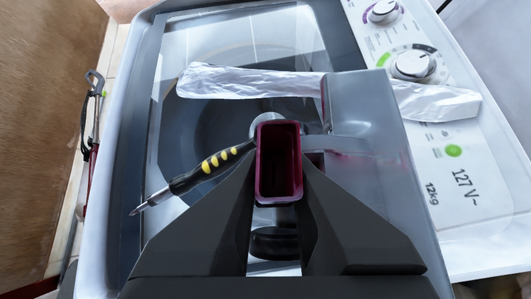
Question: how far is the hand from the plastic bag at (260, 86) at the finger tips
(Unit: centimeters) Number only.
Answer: 22.4

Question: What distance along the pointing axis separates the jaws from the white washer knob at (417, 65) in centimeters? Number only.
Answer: 21.0

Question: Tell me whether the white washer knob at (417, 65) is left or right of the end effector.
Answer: right

